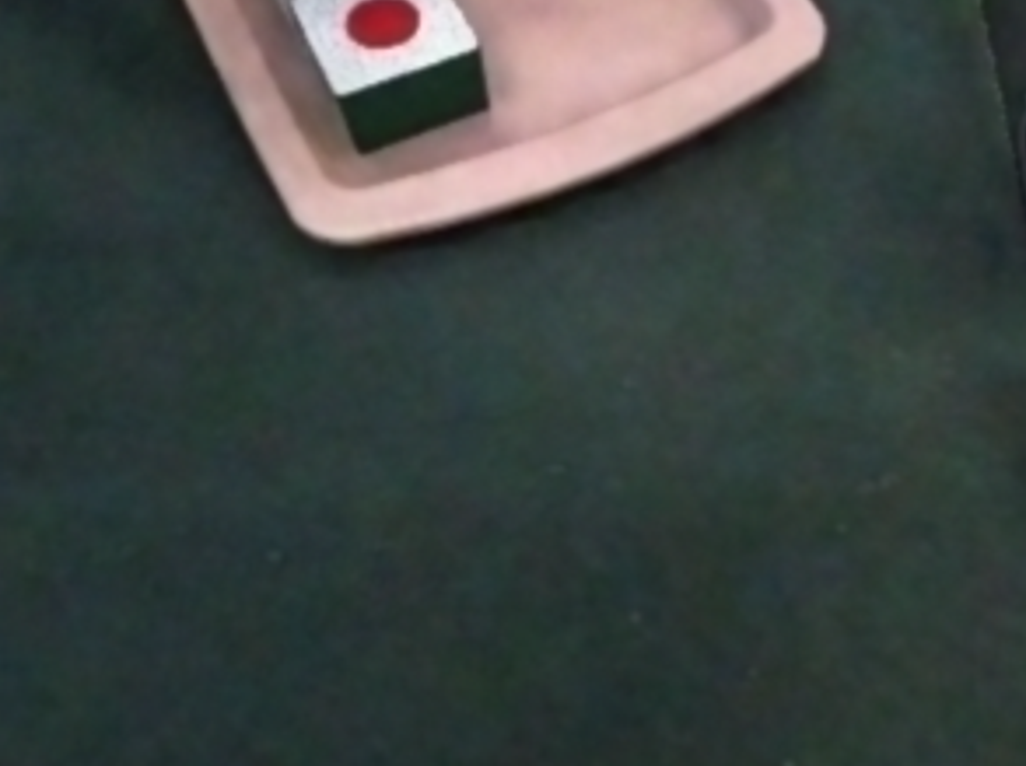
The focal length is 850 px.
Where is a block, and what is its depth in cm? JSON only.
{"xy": [414, 33], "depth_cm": 20.5}
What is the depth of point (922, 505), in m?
0.18
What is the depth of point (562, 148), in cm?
20.7
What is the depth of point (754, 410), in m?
0.19
